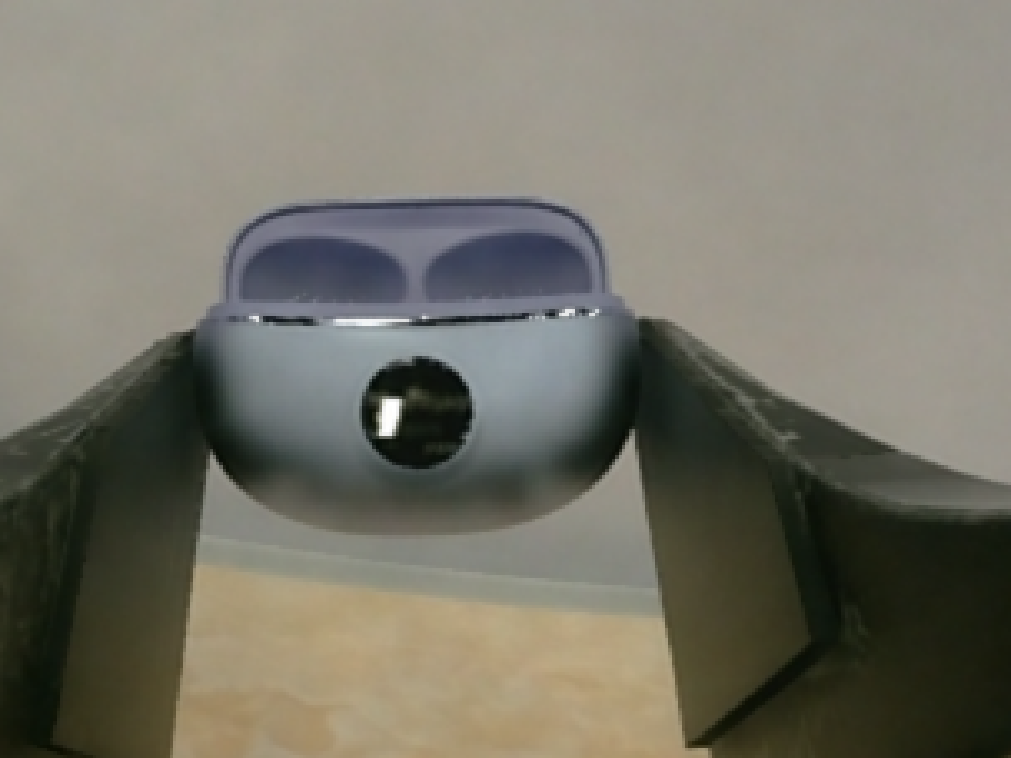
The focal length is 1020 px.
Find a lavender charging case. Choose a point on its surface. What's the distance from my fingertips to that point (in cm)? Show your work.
Where the fingertips would meet: pixel (415, 321), depth ≈ 14.7 cm
Lavender charging case: pixel (437, 420), depth ≈ 13.2 cm
Ahead = object depth − fingertip depth = 13.2 − 14.7 = -1.5 cm
Right of the fingertips ≈ 0.3 cm
Down from the fingertips ≈ 1.2 cm
Total distance = √(ahead² + right² + down²) = √((-1.5)² + 0.3² + 1.2²) = 1.9 cm
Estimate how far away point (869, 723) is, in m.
0.072
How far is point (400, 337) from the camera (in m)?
0.135
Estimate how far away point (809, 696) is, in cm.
8.6
